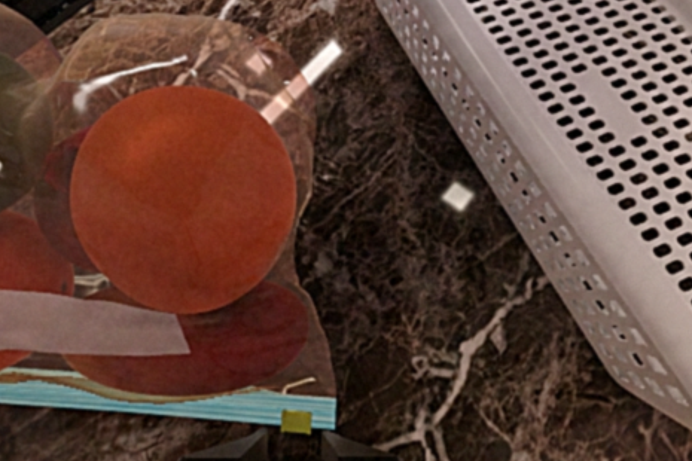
Input: Test item: indicate whether the spot at pixel (494,253) is located left or right of the gripper.
Output: Right.
Input: Test item: indicate whether the spot at pixel (654,210) is located left or right of the gripper.
Output: Right.
Input: Test item: indicate whether the spot at pixel (642,26) is located left or right of the gripper.
Output: Right.
Input: From the tips of the fingers, how far forward along the approach axis is the spot at pixel (642,26) (cm)?
Output: 7.9 centimeters.
Input: What depth would a depth sensor at the camera report for the spot at pixel (494,253) (cm)?
Output: 22.4 centimeters.
Input: From the end effector's own viewpoint, up or down to point at the spot at pixel (642,26)?
Output: Up.
Input: Robot, how far forward along the tool axis is the spot at pixel (654,210) from your fingertips (cm)?
Output: 3.8 centimeters.
